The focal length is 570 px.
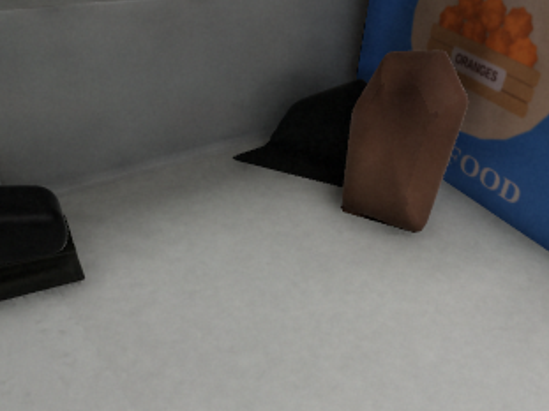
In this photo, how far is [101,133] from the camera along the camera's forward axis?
32.9cm

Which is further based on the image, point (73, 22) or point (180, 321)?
point (73, 22)

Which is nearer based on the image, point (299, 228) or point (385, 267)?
point (385, 267)

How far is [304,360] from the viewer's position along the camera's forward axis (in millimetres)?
246

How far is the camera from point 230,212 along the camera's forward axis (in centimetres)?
32.6

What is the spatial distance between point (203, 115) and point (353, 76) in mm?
120

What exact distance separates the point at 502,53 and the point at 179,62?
17.7 centimetres

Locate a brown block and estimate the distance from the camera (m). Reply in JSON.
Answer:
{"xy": [424, 124], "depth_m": 0.284}

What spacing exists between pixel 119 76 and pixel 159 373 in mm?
158

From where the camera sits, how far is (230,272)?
0.944 ft

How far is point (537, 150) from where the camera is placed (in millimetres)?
298

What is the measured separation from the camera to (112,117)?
32.7 centimetres

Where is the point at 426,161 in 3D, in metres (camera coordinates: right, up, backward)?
(0.080, 0.023, -0.292)

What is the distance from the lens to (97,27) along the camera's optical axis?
0.298 meters

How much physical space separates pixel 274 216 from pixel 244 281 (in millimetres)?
55

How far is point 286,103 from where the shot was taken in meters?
0.392

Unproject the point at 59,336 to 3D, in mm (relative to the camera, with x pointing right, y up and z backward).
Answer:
(-86, -54, -253)

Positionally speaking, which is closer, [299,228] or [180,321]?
[180,321]
